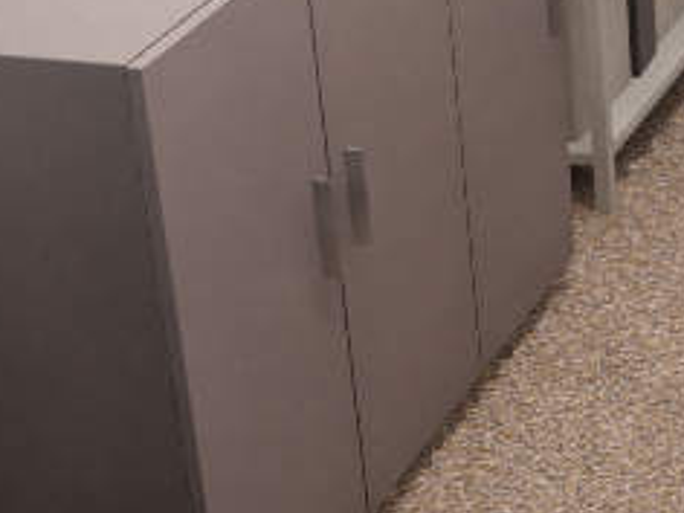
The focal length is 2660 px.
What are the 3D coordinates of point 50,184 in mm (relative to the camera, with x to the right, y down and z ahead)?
(-336, -84, 3143)

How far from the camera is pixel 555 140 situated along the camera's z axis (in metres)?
4.284

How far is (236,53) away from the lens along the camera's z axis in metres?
3.230

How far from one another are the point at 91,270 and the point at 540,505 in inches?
36.06

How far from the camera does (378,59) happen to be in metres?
3.614

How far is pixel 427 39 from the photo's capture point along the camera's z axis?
3.763m

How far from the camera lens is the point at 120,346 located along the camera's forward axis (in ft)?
10.526

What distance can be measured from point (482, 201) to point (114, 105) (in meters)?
1.072

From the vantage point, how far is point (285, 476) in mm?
3470

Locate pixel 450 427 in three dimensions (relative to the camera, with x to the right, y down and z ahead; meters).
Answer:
(0.164, 0.259, 4.033)

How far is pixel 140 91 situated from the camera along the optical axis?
303.6cm

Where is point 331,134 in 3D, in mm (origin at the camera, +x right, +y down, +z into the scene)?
(-13, -159, 3501)

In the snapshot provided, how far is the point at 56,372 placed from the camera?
3267mm

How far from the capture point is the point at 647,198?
15.421 ft
